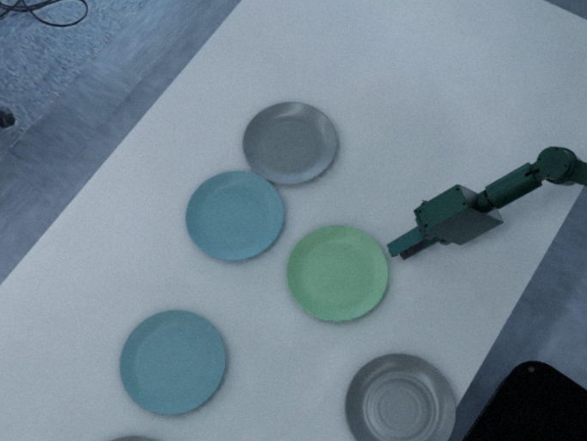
In the real scene, the green plate seen at (359, 270) and the teal plate seen at (184, 356) are separated by 35 centimetres, point to point.
Subtracting the depth of the green plate seen at (359, 270) from that of the surface at (59, 24) gives 121 centimetres.
The teal plate seen at (184, 356) appears at a camera distance of 133 centimetres.
Measured in 3D, the distance from the surface at (432, 419) to the grey plate seen at (402, 418) is 5 centimetres.
Looking through the camera, the surface at (519, 323) is about 211 centimetres away.
The distance from the camera to the grey plate seen at (402, 418) is 127 centimetres.
